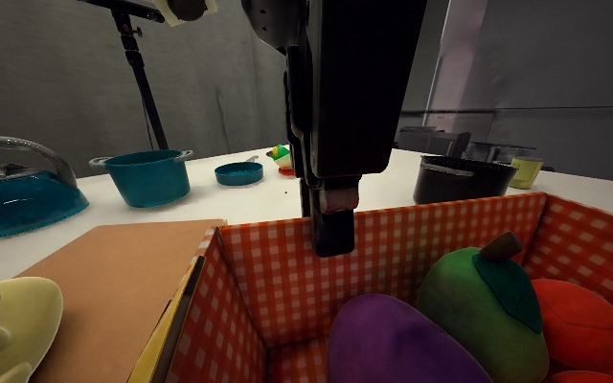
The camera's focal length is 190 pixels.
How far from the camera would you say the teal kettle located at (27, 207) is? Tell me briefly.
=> Its depth is about 268 mm.
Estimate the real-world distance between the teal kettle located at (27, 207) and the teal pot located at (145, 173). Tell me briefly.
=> approx 151 mm
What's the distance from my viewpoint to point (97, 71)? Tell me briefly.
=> Maybe 731 mm.
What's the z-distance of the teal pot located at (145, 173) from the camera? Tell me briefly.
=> Maybe 305 mm.
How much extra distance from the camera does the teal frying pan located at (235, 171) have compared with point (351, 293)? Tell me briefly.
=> Just about 374 mm.
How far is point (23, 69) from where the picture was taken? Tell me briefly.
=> About 626 mm.
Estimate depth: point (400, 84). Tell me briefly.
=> Estimated at 54 mm.
